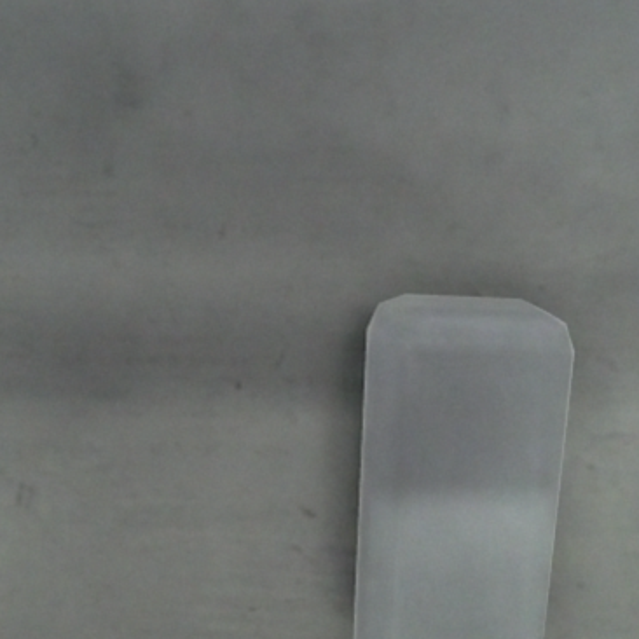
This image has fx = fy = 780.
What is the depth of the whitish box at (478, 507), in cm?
15.5
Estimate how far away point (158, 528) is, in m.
0.187
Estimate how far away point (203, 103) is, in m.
0.164
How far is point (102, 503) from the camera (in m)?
0.185
